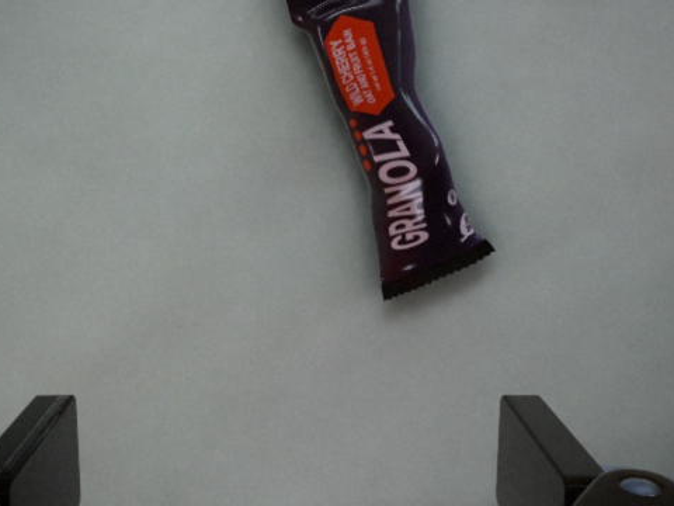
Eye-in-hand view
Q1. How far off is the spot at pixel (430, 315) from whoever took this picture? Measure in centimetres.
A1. 39.0

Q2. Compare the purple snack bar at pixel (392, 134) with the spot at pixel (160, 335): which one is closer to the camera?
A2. purple snack bar at pixel (392, 134)

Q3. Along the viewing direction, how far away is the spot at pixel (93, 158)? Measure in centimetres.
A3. 35.8

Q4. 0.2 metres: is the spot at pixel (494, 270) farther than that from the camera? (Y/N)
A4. Y

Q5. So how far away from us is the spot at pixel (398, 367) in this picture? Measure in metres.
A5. 0.399

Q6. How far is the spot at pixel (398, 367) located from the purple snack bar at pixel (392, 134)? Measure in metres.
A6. 0.119

